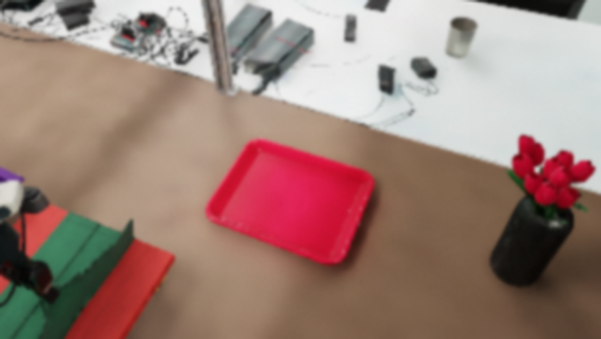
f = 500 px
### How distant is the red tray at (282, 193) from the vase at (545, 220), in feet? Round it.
2ft

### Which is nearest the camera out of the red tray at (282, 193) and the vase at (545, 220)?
the vase

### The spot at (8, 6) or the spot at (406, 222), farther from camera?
the spot at (8, 6)

